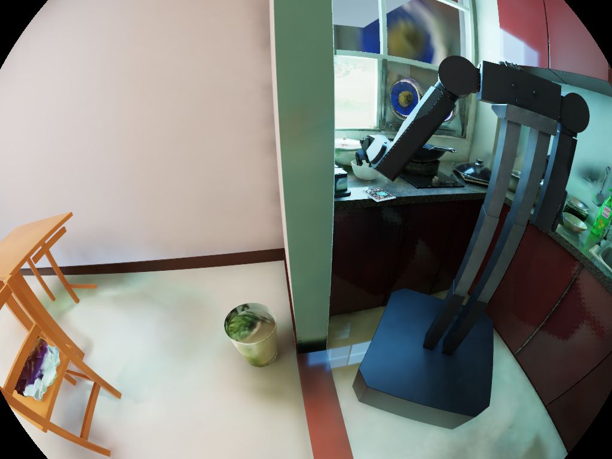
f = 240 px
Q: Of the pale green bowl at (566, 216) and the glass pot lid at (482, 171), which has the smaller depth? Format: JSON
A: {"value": "pale green bowl"}
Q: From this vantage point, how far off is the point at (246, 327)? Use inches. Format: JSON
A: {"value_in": 39}
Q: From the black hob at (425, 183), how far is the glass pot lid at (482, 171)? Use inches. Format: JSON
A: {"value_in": 18}
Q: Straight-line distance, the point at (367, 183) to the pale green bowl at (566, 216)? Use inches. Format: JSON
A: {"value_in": 46}
